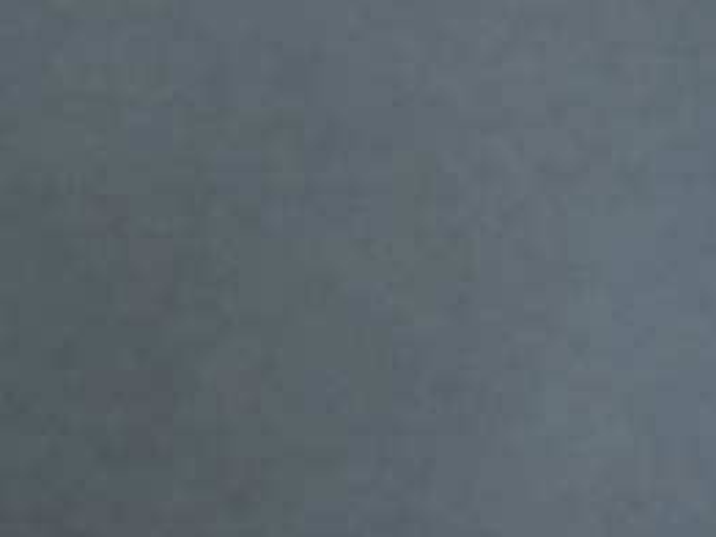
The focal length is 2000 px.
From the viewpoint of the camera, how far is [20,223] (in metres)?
0.082

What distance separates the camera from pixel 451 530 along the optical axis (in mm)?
87

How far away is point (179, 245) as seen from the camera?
0.269ft

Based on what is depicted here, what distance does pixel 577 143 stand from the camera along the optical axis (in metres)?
0.080

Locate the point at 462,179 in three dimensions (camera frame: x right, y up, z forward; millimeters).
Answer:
(4, 4, 81)

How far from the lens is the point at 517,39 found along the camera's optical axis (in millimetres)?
79

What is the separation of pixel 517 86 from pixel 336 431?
0.056ft

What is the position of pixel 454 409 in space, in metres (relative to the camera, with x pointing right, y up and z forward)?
(0.004, -0.006, 0.085)

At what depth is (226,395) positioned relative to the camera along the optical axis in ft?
0.278

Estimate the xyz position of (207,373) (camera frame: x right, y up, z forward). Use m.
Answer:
(-0.006, -0.004, 0.084)

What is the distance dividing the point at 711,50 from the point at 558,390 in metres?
0.016

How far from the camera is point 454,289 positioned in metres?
0.083

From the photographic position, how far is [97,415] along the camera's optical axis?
0.085 metres

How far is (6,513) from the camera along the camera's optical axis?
0.087 meters
